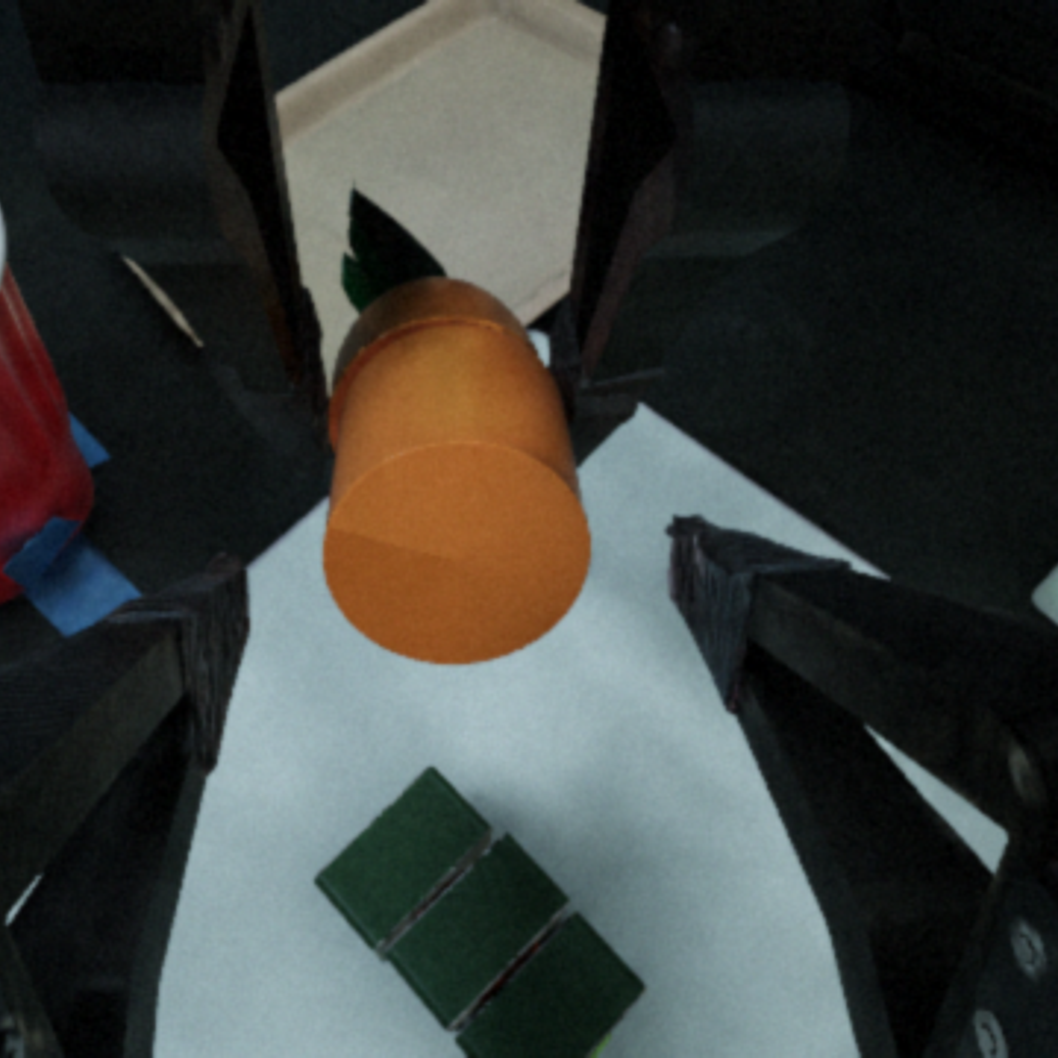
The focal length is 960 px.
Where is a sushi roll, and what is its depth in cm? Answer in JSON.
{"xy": [551, 1012], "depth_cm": 19.9}
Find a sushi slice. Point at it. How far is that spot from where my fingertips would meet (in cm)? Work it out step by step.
Where the fingertips would meet: at (455, 550), depth ≈ 14.9 cm
Sushi slice: at (436, 968), depth ≈ 20.4 cm
Ahead = object depth - fingertip depth = 20.4 - 14.9 = 5.5 cm
Right of the fingertips ≈ -0.4 cm
Down from the fingertips ≈ 9.0 cm
Straight-line distance = √(ahead² + right² + down²) = √(5.5² + (-0.4)² + 9.0²) = 10.6 cm
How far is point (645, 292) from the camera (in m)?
0.139
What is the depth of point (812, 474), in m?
0.311
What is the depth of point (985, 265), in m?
0.352
